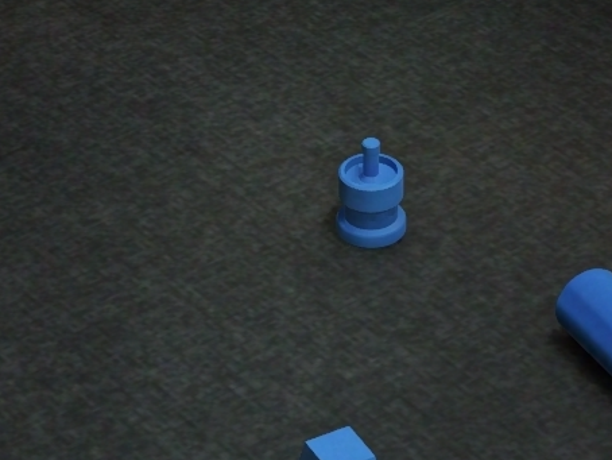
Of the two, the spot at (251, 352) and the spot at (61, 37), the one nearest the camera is the spot at (251, 352).
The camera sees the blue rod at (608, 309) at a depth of 23.7 inches.
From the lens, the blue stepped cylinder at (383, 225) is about 25.3 inches away.
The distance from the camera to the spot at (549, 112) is 26.9 inches.
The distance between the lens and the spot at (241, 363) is 24.1 inches.
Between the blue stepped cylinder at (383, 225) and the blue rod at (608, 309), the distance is 2.4 inches.
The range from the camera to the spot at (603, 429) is 23.4 inches.
